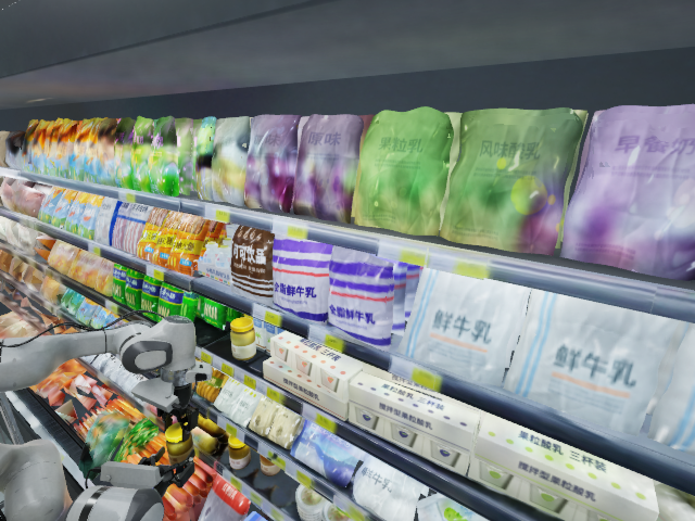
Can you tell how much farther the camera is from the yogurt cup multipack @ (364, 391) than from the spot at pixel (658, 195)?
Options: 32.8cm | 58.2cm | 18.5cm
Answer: 32.8cm
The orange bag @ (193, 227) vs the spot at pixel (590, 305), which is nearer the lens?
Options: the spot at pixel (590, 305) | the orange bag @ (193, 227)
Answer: the spot at pixel (590, 305)
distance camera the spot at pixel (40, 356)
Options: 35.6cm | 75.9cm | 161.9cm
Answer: 75.9cm
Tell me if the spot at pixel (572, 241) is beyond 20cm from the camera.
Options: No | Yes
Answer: Yes
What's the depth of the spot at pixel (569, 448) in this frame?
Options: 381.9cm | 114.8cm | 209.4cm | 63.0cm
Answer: 63.0cm
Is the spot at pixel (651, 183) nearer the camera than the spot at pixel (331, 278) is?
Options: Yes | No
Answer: Yes
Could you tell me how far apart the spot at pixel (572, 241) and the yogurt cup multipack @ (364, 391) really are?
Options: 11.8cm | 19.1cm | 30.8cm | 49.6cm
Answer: 49.6cm
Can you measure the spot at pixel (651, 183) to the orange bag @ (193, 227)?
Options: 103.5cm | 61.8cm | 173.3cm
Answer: 103.5cm
